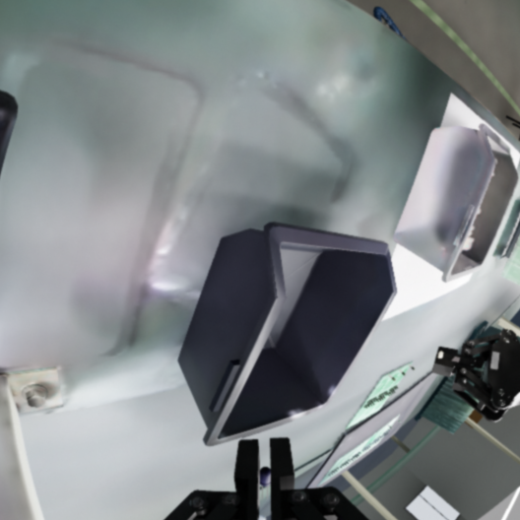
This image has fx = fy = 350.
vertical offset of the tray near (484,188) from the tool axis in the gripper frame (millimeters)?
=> 84 mm up.
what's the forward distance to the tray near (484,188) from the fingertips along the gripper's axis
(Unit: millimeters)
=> 175 mm.
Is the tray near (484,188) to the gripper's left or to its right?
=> Right.
